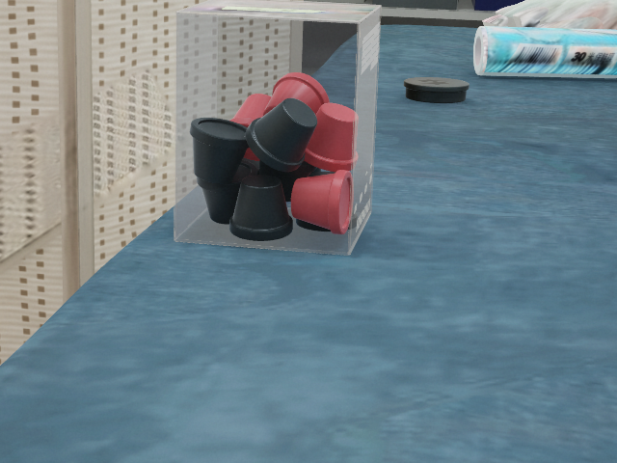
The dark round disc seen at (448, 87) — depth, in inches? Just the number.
39.9
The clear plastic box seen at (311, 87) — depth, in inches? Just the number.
22.8
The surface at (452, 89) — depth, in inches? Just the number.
40.0
